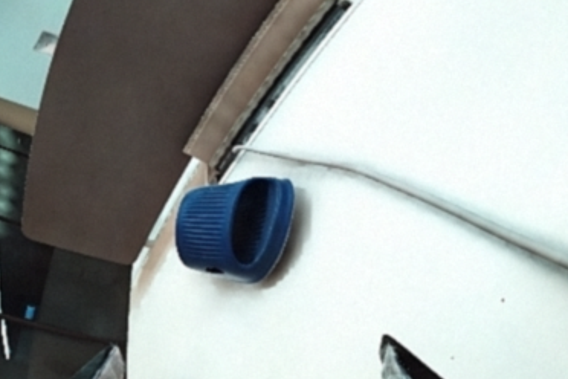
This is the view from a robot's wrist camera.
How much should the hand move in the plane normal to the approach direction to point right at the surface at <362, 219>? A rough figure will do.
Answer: Move the gripper 9 cm right and 2 cm down.
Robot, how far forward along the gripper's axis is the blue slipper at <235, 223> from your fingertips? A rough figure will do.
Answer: Approx. 30 cm.
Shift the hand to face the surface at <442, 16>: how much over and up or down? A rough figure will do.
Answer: Just 17 cm right and 16 cm up.
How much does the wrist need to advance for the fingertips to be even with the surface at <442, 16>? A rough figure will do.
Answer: 20 cm in the pointing direction.
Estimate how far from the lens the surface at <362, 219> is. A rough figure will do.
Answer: Roughly 26 cm from the viewpoint.
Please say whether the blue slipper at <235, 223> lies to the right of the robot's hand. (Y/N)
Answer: N
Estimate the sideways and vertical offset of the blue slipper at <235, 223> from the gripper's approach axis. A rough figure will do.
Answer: Go 2 cm left and 8 cm down.
